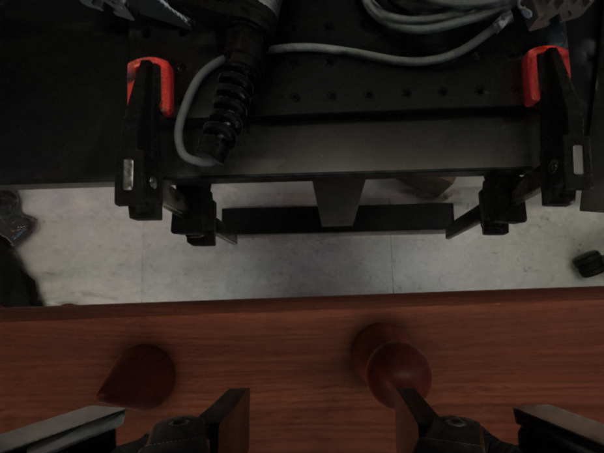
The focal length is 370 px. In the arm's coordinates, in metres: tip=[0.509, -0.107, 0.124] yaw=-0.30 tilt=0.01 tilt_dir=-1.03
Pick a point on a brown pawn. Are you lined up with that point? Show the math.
Brown pawn: at (378, 342)
Going straight down, the gripper lands at: (326, 361)
Error right in the picture ≈ 0.029 m
Error up in the picture ≈ 0.015 m
Picture right, in the arm's axes = (cos(yaw), sin(yaw)) = (cos(-0.30), sin(-0.30)) = (0.955, -0.296)
Picture up, in the arm's axes = (-sin(yaw), cos(yaw)) = (0.296, 0.955)
Move = error right × picture right + error up × picture up = 0.029 × (0.955, -0.296) + 0.015 × (0.296, 0.955) = (0.032, 0.006) m
Target = tip + move = (0.509, -0.107) + (0.032, 0.006) = (0.541, -0.101) m
Distance to move = √(0.032² + 0.006²) = 0.033 m
Lined up (within 0.02 m)? 0.033 ≥ 0.02, so no
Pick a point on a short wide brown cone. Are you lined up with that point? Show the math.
Short wide brown cone: at (134, 384)
Going straight down, the gripper lands at: (326, 361)
Error right in the picture ≈ -0.105 m
Error up in the picture ≈ -0.007 m
Picture right, in the arm's axes = (cos(yaw), sin(yaw)) = (cos(-0.30), sin(-0.30)) = (0.955, -0.296)
Picture up, in the arm's axes = (-sin(yaw), cos(yaw)) = (0.296, 0.955)
Move = error right × picture right + error up × picture up = -0.105 × (0.955, -0.296) + (-0.007) × (0.296, 0.955) = (-0.102, 0.024) m
Target = tip + move = (0.509, -0.107) + (-0.102, 0.024) = (0.407, -0.083) m
Distance to move = √((-0.102)² + 0.024²) = 0.105 m
Lined up (within 0.02 m)? 0.105 ≥ 0.02, so no
